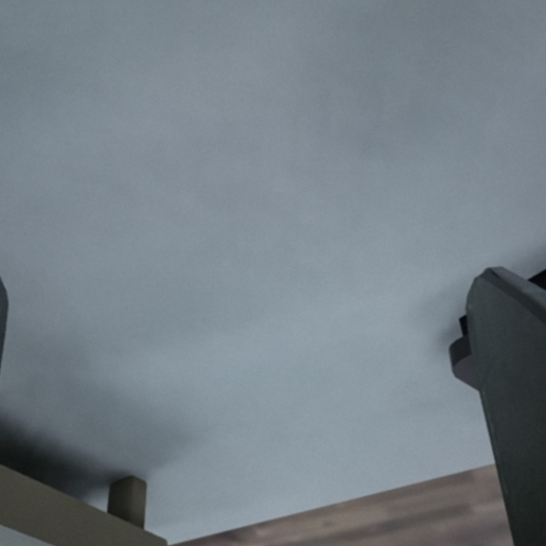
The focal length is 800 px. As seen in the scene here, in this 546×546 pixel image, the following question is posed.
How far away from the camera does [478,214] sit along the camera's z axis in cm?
29.2

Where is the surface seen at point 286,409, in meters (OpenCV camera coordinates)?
(0.007, 0.067, 0.391)

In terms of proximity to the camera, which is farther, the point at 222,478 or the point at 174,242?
the point at 222,478

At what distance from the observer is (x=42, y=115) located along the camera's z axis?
25.1cm

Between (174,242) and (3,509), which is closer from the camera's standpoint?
(174,242)

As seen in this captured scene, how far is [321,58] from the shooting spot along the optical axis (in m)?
0.239

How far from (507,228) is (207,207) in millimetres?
112

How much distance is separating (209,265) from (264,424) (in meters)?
0.124

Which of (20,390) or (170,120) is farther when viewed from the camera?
(20,390)

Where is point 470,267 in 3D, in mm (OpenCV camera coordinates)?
(78, -2, 315)

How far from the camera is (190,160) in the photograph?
26.7 centimetres

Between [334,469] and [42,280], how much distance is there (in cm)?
20.9

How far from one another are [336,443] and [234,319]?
0.121 meters

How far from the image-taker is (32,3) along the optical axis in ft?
0.729

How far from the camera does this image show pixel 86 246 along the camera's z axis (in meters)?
0.297

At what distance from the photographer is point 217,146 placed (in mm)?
263

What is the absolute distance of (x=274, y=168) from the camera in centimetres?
27.1
